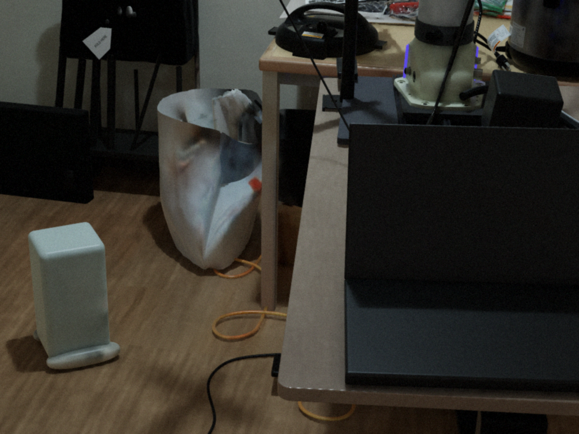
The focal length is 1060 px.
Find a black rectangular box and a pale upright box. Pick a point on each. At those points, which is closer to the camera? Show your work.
Black rectangular box: pixel (25, 134), depth ≈ 347.7 cm
Pale upright box: pixel (64, 319), depth ≈ 261.6 cm
Compare the depths: 261.6 < 347.7
Closer: pale upright box
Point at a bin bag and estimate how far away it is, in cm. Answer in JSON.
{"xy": [203, 194], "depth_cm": 303.0}
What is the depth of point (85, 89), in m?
3.719
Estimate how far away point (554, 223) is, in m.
1.458
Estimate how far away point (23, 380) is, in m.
2.625
